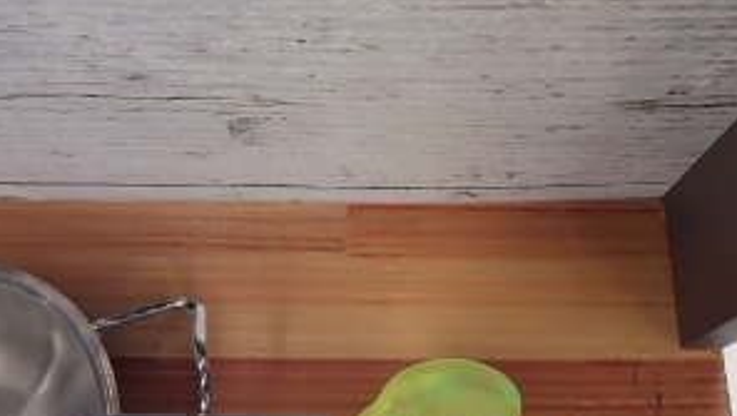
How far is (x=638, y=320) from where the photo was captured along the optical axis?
0.630 ft

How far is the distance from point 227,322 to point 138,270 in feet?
0.11

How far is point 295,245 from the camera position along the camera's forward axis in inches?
8.21

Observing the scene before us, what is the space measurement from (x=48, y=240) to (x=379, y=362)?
0.11m

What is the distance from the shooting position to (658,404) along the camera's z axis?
0.18 metres

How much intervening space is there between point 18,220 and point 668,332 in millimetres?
200

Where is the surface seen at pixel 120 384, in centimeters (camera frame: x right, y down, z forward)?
(-6.9, 5.0, 19.9)

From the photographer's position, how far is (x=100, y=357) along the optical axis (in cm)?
17.0

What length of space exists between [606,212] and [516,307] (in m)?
0.04

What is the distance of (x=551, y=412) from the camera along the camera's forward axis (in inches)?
7.33

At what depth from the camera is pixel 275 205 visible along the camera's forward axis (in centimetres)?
21.3

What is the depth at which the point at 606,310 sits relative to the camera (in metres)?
0.19

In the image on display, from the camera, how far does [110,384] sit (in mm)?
168

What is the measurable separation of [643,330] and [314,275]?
99mm

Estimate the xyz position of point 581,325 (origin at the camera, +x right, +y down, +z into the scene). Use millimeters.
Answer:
(63, 35, 193)

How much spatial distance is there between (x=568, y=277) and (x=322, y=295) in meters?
0.07

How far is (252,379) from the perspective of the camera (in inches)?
7.73

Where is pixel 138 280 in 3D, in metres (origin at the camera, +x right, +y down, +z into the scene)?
(-0.068, 0.022, 0.209)
